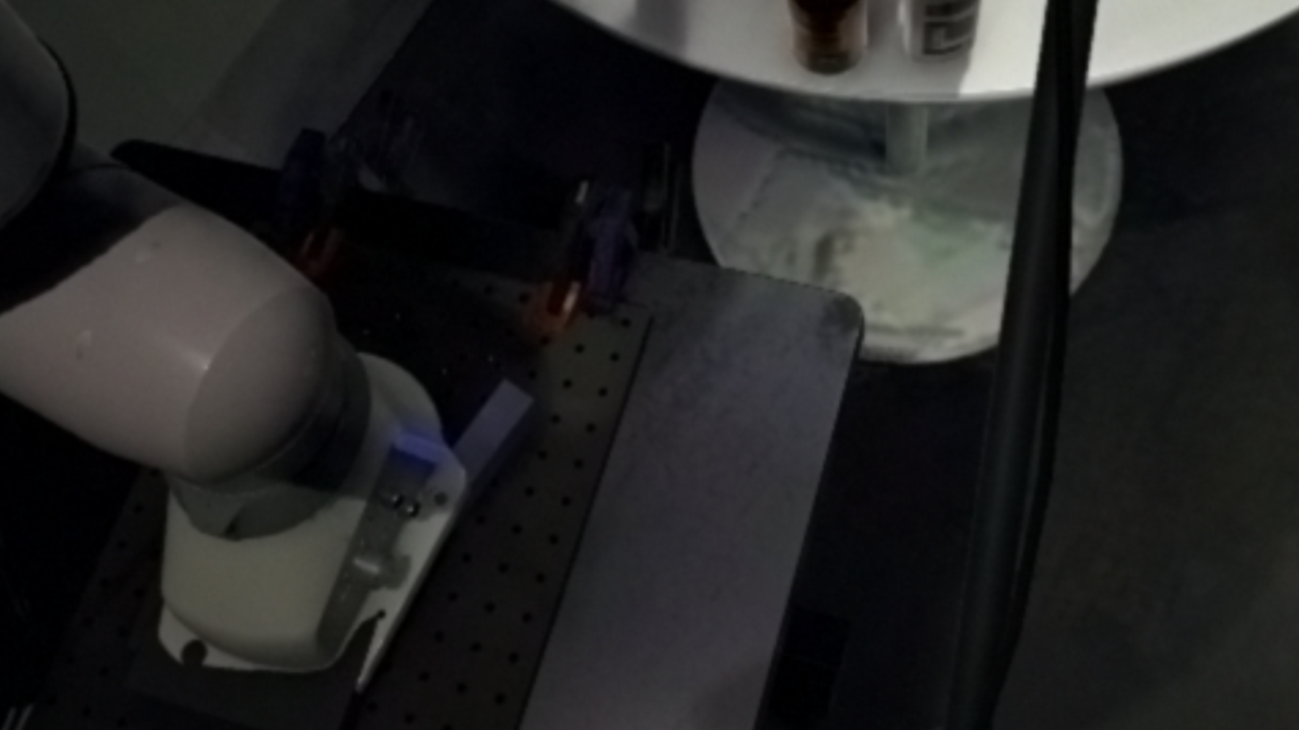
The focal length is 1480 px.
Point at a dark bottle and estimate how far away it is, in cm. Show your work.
Location: (829, 39)
Edges: (787, 16), (866, 16)
Apparent size = 866 − 787 = 79 px
Actual size ≈ 4.9 cm
Distance = focal length × actual size / apparent size = 1480 × 4.9 / 79 = 91.8 cm
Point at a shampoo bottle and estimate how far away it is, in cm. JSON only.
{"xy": [936, 39], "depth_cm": 92.9}
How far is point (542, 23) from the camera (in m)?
2.25
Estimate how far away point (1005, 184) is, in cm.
206.2
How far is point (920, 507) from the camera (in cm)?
190.6
